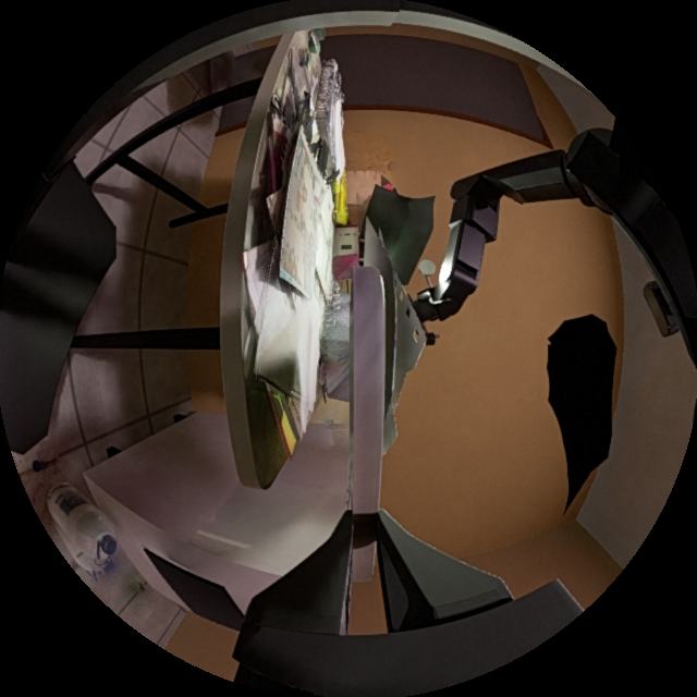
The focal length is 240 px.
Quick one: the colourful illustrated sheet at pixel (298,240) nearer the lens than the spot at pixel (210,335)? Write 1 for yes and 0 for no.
1
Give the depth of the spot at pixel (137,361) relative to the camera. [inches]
~28.2 in
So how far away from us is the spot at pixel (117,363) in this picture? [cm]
~60.7 cm
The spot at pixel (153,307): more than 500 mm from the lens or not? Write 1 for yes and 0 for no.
1
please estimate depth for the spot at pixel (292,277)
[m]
~0.219 m
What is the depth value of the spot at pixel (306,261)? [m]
~0.276 m
